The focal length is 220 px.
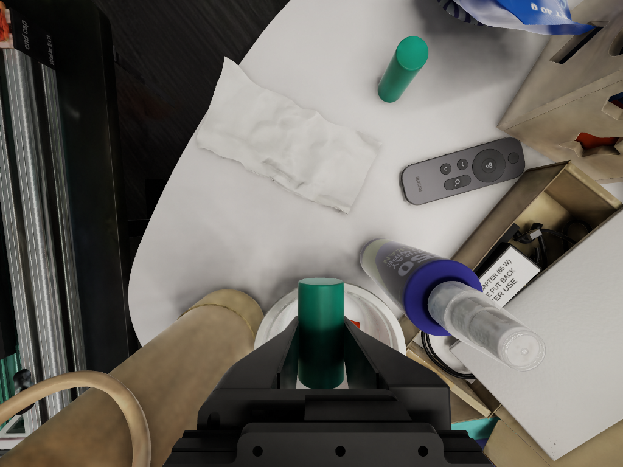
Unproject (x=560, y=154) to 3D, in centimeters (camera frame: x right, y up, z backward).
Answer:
(28.2, 9.0, -25.2)

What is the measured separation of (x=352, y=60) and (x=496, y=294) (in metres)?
0.308

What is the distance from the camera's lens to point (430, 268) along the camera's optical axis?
14.0 cm

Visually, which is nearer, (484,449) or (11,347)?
(484,449)

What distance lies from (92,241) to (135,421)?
280mm

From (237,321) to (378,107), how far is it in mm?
287

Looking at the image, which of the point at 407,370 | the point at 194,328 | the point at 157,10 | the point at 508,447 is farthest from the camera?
the point at 157,10

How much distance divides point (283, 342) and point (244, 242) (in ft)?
0.631

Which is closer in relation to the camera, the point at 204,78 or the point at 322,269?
the point at 322,269

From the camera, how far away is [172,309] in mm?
288

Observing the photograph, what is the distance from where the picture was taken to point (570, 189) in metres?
0.242

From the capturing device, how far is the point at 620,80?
164mm

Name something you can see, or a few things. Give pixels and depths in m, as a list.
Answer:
- white napkin [318,158]: 0.263 m
- dark grey remote [419,190]: 0.265 m
- purple spray bottle [410,287]: 0.141 m
- green block [313,302]: 0.130 m

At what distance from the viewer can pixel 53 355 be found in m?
0.252

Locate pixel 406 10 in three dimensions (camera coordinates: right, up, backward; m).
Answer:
(0.109, 0.255, -0.255)

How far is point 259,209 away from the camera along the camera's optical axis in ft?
0.906

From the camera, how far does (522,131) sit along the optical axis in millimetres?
250

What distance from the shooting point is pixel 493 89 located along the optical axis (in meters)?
0.262
